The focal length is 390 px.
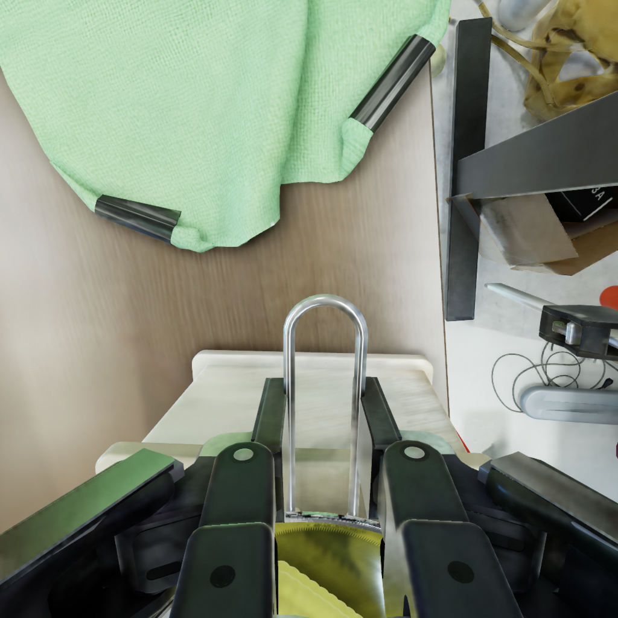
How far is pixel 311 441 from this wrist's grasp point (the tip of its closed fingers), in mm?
46

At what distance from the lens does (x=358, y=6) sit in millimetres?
199

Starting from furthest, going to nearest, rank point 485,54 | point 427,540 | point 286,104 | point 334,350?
point 485,54 > point 334,350 > point 286,104 > point 427,540

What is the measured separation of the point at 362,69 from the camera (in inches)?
8.11

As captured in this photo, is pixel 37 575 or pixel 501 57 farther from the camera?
pixel 501 57

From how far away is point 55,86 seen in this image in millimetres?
218

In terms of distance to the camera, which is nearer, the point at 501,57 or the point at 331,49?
the point at 331,49

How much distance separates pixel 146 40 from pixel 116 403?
0.728 feet

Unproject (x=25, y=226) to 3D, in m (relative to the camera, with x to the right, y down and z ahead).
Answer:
(-0.176, -0.052, 0.243)

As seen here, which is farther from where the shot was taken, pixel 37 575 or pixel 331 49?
pixel 331 49

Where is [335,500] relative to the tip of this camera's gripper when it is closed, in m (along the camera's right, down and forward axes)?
(0.005, 0.038, 0.019)

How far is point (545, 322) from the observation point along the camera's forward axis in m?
0.258

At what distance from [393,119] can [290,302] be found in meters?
0.118

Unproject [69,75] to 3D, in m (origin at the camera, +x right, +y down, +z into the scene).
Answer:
(-0.132, -0.129, 0.216)

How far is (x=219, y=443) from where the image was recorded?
0.299 feet

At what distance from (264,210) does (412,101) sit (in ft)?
0.323

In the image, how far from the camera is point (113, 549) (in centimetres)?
7.7

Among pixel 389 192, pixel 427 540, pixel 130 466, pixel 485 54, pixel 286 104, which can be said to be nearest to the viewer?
pixel 427 540

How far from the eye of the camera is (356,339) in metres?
0.103

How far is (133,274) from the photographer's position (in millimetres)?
245

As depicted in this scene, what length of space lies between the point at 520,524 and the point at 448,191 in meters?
0.901

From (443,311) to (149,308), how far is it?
184 mm

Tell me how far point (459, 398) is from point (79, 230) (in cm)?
94.8

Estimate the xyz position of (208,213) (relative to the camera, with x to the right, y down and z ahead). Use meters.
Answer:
(-0.059, -0.056, 0.231)

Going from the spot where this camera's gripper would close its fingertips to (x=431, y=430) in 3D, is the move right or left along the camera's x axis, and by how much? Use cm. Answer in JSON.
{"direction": "right", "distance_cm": 5.0}

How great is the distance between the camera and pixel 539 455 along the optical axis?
1005 mm

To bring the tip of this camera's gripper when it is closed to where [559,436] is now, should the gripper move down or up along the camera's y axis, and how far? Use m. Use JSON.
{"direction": "down", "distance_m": 0.291}
